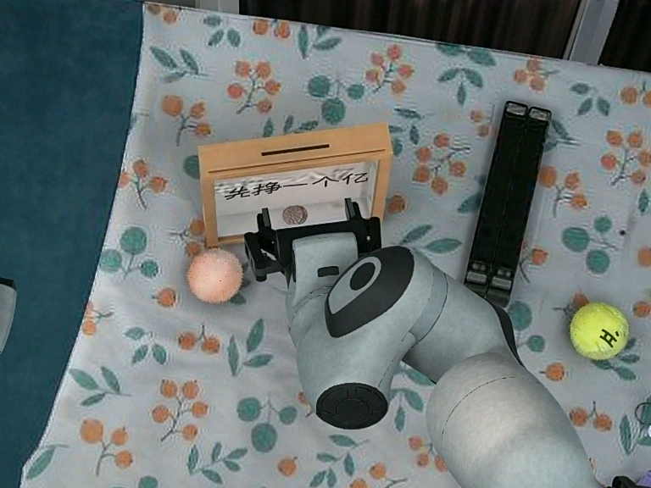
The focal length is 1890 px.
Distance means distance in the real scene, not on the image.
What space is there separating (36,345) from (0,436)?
12.0 centimetres

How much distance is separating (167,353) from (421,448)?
12.86 inches

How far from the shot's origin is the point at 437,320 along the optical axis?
1.807m

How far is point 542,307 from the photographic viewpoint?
231.4cm

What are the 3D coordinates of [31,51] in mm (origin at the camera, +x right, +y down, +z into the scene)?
(-376, -247, 2417)

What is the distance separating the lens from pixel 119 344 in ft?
7.487

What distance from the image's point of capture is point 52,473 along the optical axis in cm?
222.4

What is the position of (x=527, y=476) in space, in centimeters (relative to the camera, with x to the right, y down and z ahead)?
(16.2, 18.6, 151.3)

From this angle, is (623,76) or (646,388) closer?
(646,388)

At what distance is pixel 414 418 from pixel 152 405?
0.315m

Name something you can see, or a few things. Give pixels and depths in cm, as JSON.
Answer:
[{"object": "pale peach ball", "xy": [212, 284], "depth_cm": 225.6}, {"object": "yellow green tennis ball", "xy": [593, 320], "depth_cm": 224.2}, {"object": "black folded stand", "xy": [503, 221], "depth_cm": 232.5}]

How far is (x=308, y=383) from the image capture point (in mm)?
1821

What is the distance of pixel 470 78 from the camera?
2.421 m

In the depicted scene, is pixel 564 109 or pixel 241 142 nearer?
pixel 241 142

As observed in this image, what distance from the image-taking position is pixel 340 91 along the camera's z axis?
240.9cm

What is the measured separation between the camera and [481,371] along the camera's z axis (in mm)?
1608

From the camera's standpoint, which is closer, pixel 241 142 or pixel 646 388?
pixel 241 142

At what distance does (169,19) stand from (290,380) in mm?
510
